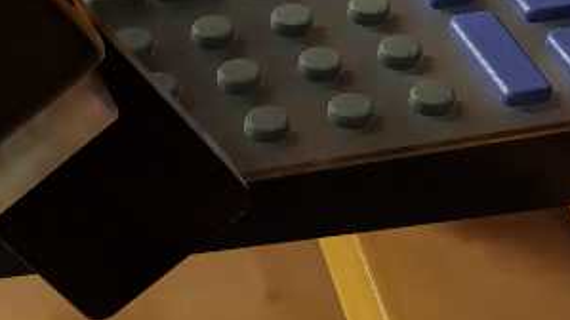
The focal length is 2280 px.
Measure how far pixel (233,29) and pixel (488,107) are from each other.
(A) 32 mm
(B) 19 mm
(A) 32 mm

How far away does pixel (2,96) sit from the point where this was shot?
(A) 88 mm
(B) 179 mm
(B) 179 mm

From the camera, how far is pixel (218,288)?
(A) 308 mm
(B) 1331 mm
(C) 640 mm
(C) 640 mm

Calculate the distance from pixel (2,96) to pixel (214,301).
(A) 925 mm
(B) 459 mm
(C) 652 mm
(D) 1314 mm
(B) 459 mm

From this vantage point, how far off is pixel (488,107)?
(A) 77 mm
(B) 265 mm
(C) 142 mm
(B) 265 mm

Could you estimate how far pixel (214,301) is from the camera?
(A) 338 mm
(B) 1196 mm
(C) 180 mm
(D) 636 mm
(D) 636 mm

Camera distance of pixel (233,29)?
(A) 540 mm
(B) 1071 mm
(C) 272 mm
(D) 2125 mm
(C) 272 mm

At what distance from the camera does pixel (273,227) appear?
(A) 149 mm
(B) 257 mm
(B) 257 mm

